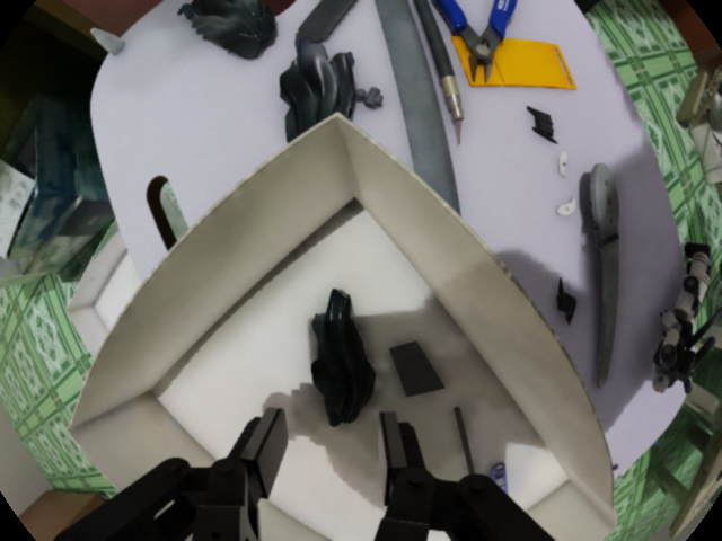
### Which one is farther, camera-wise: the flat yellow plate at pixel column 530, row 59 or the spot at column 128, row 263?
The spot at column 128, row 263.

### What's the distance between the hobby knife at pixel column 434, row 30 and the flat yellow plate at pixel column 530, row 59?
2.6 inches.

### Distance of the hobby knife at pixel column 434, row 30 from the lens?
4.7 inches.

